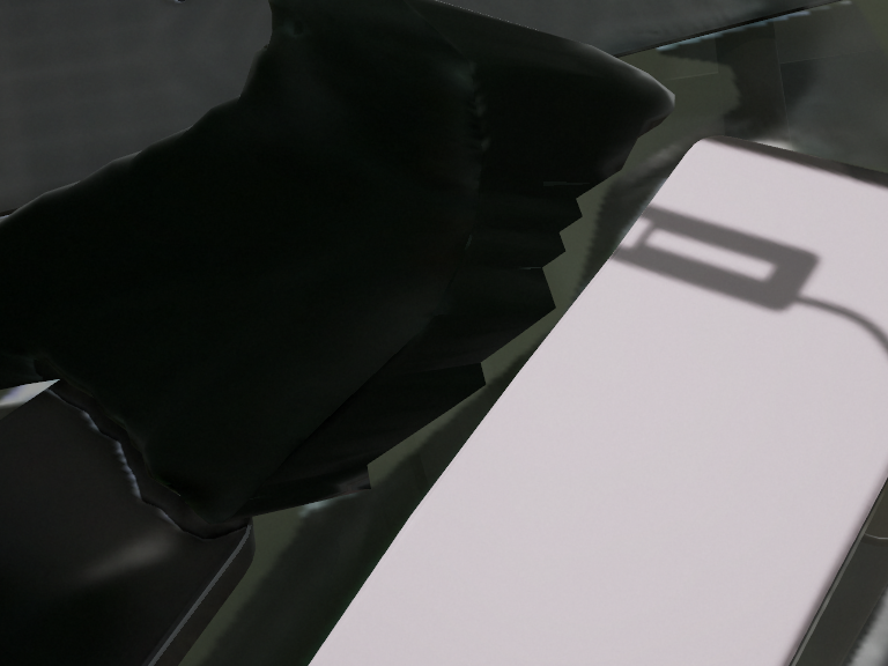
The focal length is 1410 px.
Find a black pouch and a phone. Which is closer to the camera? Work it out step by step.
Black pouch: at (212, 320), depth ≈ 20.8 cm
Phone: at (734, 303), depth ≈ 23.6 cm
Depths: 20.8 < 23.6
Closer to the camera: black pouch
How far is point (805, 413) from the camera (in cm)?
22.2
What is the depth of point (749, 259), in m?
0.243
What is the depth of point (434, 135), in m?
0.226
